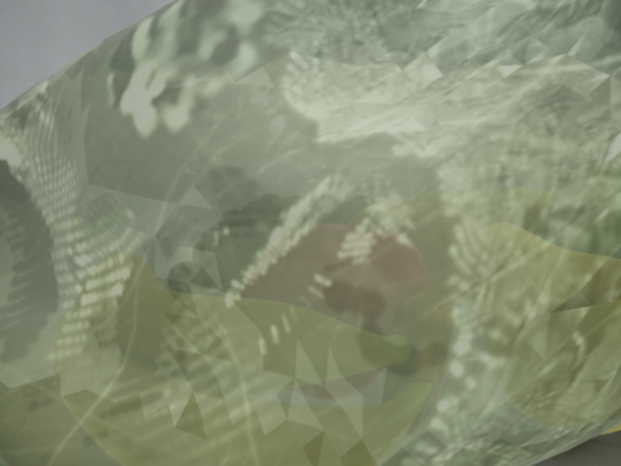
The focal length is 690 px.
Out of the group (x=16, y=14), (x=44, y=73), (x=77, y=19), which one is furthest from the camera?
(x=77, y=19)

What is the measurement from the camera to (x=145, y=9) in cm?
70.0

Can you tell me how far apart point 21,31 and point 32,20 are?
0.02 metres

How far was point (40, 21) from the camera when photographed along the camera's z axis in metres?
0.54

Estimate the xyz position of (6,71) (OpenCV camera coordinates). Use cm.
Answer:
(-22.6, -12.0, 51.0)

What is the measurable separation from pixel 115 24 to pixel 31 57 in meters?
0.13

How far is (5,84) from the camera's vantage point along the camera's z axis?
50.9 cm

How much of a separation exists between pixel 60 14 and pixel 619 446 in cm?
51.7

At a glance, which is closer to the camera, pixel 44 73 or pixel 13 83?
pixel 13 83

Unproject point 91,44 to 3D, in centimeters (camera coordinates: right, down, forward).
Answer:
(-19.5, -16.8, 61.2)

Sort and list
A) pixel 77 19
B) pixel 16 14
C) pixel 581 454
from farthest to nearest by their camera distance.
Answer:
pixel 77 19, pixel 16 14, pixel 581 454

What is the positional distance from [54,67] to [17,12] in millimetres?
56

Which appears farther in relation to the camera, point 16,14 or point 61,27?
point 61,27

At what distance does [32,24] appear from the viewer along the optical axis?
535 millimetres

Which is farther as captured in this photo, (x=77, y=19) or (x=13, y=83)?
(x=77, y=19)

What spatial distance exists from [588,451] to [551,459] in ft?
0.05

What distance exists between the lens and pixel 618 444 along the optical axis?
26.1cm

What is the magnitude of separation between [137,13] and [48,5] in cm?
14.5

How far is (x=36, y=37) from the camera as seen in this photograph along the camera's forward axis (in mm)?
540

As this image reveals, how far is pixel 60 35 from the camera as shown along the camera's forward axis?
1.864 ft

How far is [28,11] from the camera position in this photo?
0.53 metres

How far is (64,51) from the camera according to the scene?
0.57 metres

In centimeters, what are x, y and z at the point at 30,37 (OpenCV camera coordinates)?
(-21.8, -15.2, 53.3)
